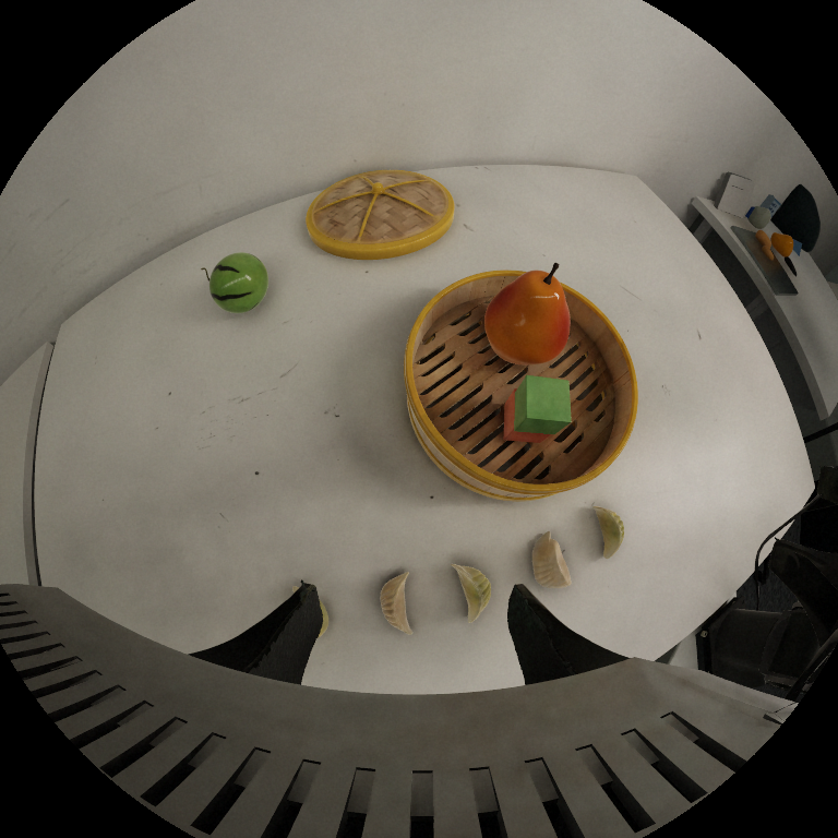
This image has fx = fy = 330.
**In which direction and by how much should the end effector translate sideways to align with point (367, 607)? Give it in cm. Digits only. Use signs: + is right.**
-4.5

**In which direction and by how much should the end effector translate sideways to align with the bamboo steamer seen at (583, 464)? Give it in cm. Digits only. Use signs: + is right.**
+15.3

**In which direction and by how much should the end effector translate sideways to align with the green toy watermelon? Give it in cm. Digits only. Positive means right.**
-20.7

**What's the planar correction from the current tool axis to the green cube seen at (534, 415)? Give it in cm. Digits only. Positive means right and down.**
(+8.2, -6.2)

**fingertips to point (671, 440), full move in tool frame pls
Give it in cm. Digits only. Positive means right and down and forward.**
(+30.3, -1.7, +18.8)

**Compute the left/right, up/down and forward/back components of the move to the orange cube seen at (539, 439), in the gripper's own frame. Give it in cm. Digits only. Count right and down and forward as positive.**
(+10.7, -3.2, +15.3)

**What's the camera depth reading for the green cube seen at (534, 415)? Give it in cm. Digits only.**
21.8

